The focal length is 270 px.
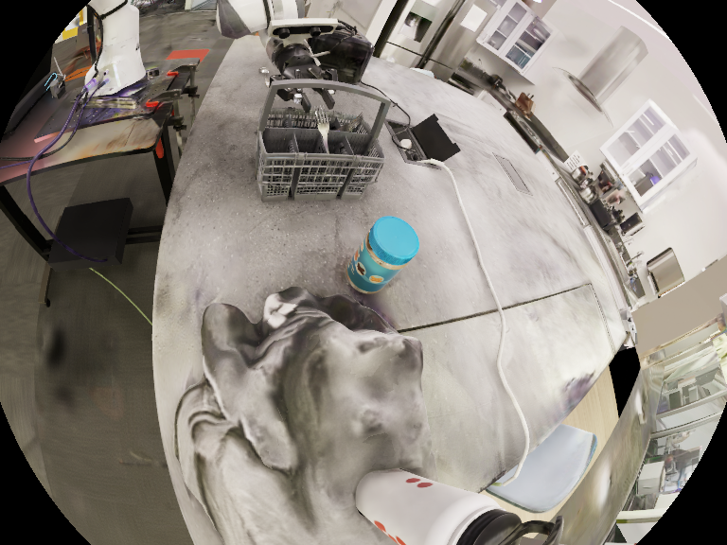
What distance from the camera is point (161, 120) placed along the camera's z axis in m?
0.45

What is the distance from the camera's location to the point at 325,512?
240 mm

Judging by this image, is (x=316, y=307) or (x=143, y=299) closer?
(x=316, y=307)

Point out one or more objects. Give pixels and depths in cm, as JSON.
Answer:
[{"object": "grey cutlery box", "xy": [296, 150], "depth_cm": 40.2}, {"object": "blue peanut butter jar", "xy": [367, 279], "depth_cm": 40.5}, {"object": "white cable", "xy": [487, 277], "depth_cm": 57.3}]

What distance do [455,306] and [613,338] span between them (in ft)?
3.35

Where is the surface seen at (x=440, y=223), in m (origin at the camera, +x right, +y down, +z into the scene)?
(0.185, -0.117, 0.612)

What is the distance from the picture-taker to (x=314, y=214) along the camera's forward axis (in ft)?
1.60

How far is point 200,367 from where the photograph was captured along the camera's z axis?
301mm

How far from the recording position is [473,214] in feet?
2.27

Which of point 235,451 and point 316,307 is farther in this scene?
point 316,307

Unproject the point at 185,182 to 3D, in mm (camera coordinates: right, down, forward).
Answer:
(-346, -175, 414)

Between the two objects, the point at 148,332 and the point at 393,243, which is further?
the point at 148,332

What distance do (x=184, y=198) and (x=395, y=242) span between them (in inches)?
15.29

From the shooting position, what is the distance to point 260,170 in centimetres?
42.7

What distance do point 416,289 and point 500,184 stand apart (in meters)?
0.66

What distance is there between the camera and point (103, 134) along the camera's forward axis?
36.9 cm

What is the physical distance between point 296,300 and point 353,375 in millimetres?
138

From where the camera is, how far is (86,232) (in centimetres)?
79.1
